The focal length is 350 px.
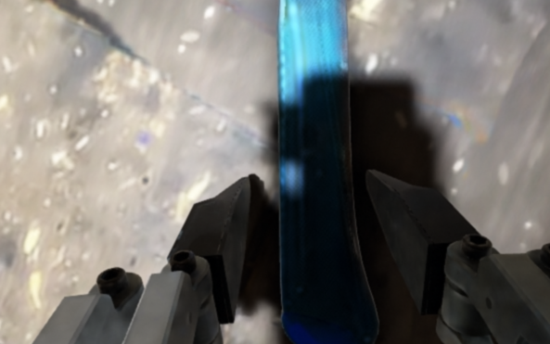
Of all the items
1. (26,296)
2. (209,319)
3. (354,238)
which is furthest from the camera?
(26,296)

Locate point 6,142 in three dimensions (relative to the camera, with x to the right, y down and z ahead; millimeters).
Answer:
(-114, -13, 148)

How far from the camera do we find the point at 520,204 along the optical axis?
14.1cm

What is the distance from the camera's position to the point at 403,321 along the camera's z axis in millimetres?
146

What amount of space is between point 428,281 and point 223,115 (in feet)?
0.325

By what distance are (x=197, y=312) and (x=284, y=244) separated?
0.222ft

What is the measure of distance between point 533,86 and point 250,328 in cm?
15.4

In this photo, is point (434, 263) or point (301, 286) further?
point (301, 286)

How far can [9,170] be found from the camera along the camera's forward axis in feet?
0.489

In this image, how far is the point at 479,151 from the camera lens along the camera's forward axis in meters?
0.141

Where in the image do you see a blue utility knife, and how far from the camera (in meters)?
(318, 144), 0.128 meters

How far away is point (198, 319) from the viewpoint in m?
0.070

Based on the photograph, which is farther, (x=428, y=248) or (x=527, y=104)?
(x=527, y=104)

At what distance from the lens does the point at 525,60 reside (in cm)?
13.8

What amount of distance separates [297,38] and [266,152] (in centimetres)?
4.6

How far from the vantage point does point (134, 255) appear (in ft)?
0.488

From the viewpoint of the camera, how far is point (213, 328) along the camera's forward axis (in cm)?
7.3

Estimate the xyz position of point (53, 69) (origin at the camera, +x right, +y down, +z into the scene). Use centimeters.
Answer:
(-9.2, -4.3, 14.6)
